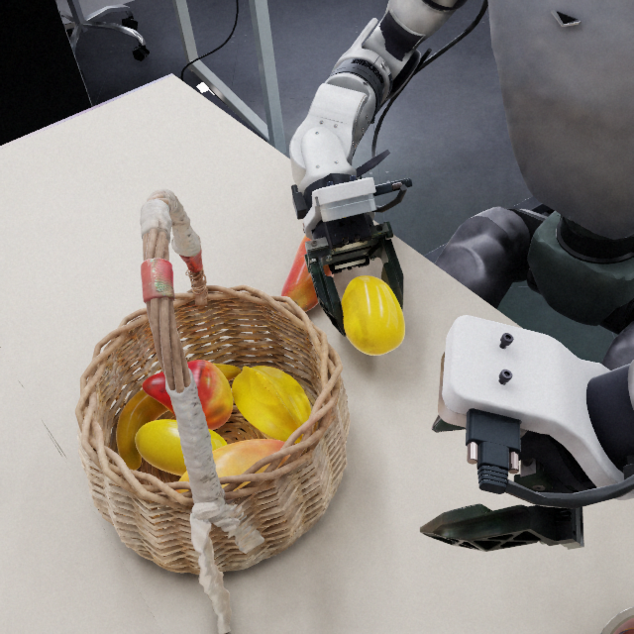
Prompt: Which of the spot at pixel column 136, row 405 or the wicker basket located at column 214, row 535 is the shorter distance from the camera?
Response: wicker basket located at column 214, row 535

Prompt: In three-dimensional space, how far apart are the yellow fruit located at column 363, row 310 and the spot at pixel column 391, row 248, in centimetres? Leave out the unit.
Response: 7.5

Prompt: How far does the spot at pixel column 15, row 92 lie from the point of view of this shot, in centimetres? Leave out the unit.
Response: 210.7

